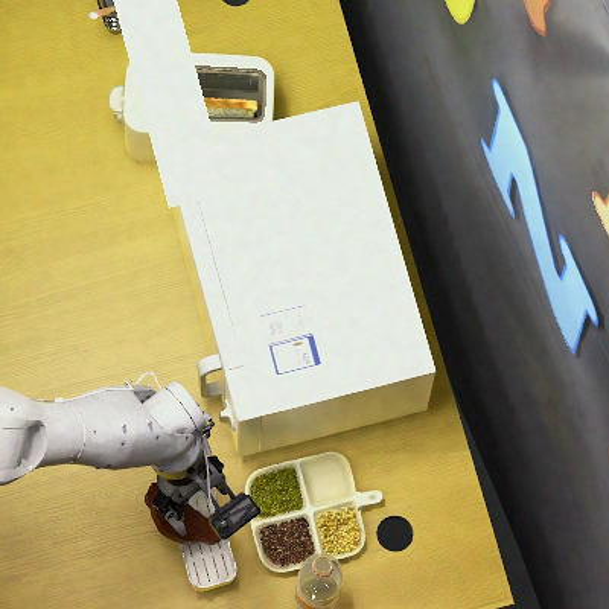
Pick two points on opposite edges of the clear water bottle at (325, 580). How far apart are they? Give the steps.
True size ≈ 6.6 cm
Edge pixels: (297, 580), (342, 580)
Apparent size = 342 - 297 = 45 px
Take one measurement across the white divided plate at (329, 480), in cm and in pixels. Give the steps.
True size ≈ 20.0 cm
Edge pixels: (251, 525), (382, 493)
Apparent size = √((382 - 251)² + (525 - 493)²) = 135 px
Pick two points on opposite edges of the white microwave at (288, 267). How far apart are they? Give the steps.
True size ≈ 46.9 cm
Edge pixels: (252, 126), (331, 433)
Apparent size = √((331 - 252)² + (433 - 126)²) = 317 px
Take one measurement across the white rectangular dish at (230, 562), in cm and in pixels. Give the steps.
True size ≈ 7.2 cm
Edge pixels: (185, 569), (232, 556)
Apparent size = √((232 - 185)² + (569 - 556)²) = 49 px
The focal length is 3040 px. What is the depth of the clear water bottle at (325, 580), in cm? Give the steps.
Depth = focal length × true size / apparent size = 3040 × 6.6 / 45 = 445.9 cm
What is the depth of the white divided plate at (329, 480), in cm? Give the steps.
Depth = focal length × true size / apparent size = 3040 × 20.0 / 135 = 450.4 cm
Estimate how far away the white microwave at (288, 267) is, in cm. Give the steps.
Depth = focal length × true size / apparent size = 3040 × 46.9 / 317 = 449.8 cm
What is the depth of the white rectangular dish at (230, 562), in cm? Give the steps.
Depth = focal length × true size / apparent size = 3040 × 7.2 / 49 = 446.7 cm
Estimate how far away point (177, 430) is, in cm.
414.6
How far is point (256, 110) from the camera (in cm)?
452.7
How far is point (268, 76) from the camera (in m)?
4.566
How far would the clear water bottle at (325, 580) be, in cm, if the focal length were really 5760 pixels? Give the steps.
Depth = focal length × true size / apparent size = 5760 × 6.6 / 45 = 844.8 cm
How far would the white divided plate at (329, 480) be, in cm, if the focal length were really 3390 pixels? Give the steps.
Depth = focal length × true size / apparent size = 3390 × 20.0 / 135 = 502.2 cm
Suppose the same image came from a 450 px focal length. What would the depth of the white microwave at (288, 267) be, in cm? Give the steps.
Depth = focal length × true size / apparent size = 450 × 46.9 / 317 = 66.6 cm
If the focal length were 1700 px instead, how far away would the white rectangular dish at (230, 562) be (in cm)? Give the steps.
Depth = focal length × true size / apparent size = 1700 × 7.2 / 49 = 249.8 cm
